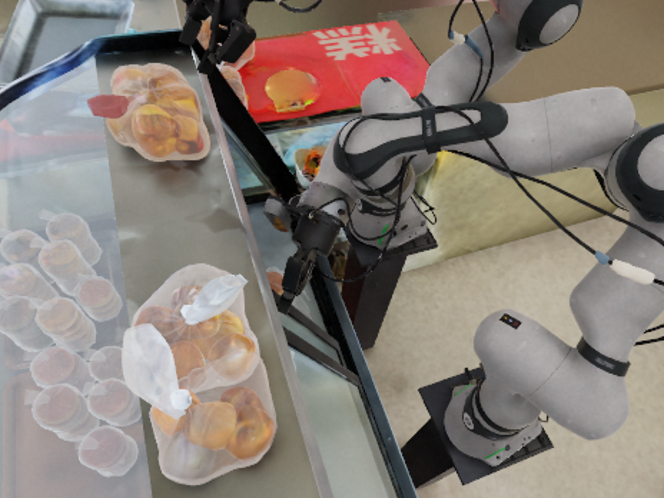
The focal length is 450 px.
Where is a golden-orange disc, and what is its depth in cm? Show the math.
Pixel: (298, 83)
Endpoints: (266, 93), (320, 84)
Apparent span = sqrt((320 - 266)^2 + (93 - 84)^2) = 55 px
Real span ≈ 15.9 cm
Distance from the camera = focal length * real span / apparent span = 450 * 15.9 / 55 = 130.1 cm
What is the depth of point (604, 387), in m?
0.655
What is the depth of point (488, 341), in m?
0.720
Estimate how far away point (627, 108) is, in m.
0.605
